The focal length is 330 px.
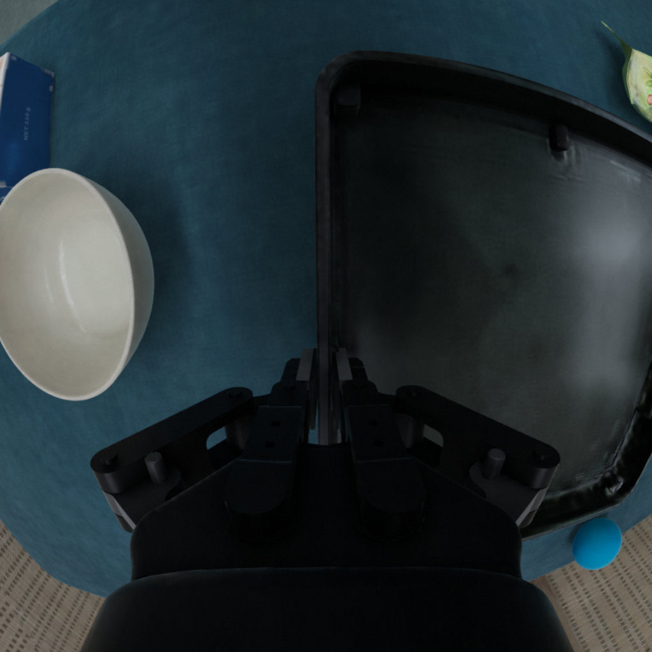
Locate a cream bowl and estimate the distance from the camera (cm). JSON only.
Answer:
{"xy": [47, 311], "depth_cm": 15.9}

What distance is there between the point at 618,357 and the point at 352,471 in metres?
0.230

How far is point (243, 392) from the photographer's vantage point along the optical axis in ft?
0.356

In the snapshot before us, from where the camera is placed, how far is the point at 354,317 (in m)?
0.162

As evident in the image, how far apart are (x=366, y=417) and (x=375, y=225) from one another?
0.097 m

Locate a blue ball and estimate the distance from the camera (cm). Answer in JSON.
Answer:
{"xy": [590, 538], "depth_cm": 22.6}

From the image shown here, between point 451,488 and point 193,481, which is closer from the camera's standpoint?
point 451,488

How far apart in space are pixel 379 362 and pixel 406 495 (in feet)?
0.382

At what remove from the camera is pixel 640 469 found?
170mm

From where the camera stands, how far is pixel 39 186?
0.113m

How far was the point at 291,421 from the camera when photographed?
3.28 inches

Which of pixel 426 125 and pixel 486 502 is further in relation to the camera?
pixel 426 125

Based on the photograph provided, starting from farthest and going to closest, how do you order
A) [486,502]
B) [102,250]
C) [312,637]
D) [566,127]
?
[102,250], [566,127], [486,502], [312,637]

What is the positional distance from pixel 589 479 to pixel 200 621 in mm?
334

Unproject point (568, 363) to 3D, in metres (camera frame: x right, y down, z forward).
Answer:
(0.157, 0.024, 0.172)

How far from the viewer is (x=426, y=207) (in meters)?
0.146

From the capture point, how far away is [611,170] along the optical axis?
0.443 feet

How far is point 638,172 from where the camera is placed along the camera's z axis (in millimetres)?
133

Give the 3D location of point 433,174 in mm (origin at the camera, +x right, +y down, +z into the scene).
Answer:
(52, -73, 141)
